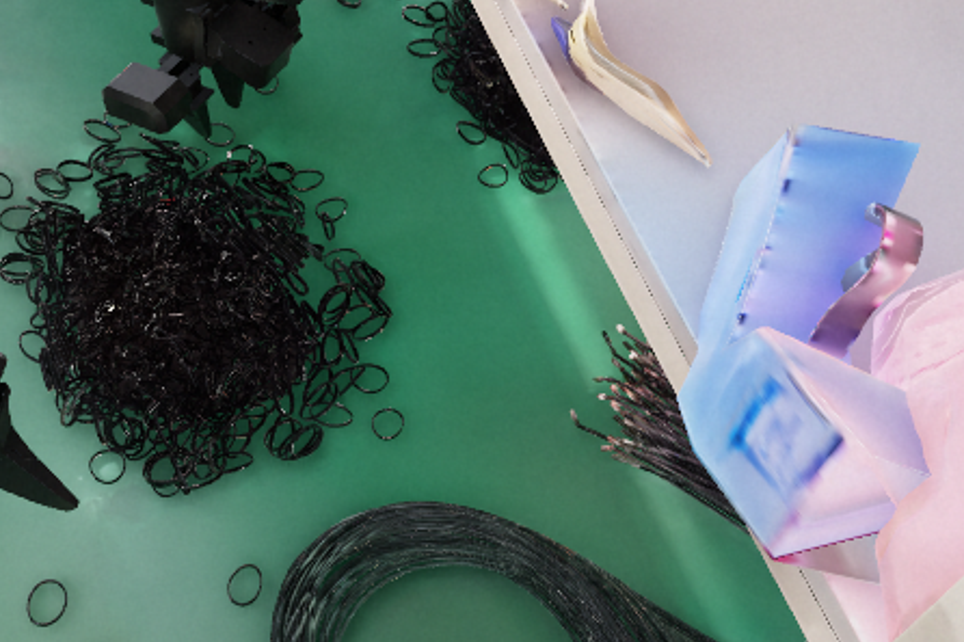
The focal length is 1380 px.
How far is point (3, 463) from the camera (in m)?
0.707
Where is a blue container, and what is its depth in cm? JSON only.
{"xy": [779, 409], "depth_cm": 58.5}
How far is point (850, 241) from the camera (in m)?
0.650
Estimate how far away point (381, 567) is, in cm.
101.6
